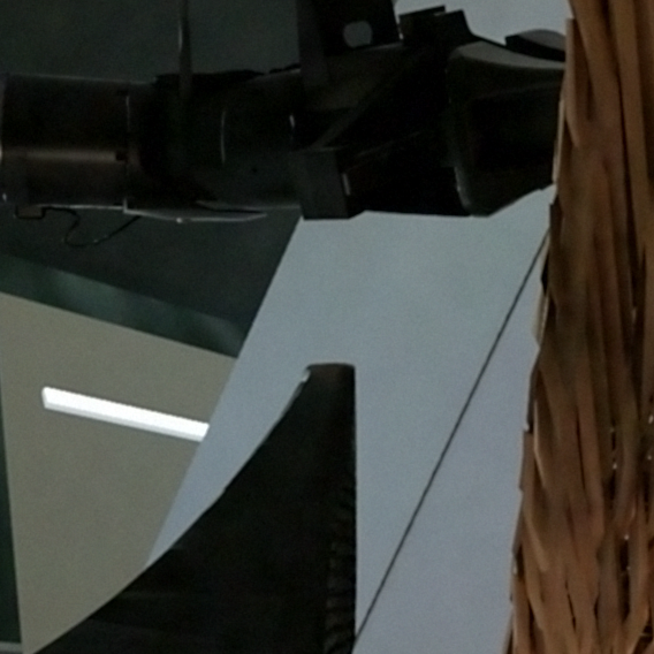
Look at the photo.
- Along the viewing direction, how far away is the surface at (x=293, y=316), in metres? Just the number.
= 0.958
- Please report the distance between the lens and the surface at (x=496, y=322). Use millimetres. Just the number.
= 666
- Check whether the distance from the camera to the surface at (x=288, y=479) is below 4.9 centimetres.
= No.
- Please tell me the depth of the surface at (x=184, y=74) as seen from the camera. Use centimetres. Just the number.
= 36.6
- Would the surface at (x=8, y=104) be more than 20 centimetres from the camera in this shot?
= Yes.
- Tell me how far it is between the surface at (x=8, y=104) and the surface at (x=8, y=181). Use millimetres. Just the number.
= 31
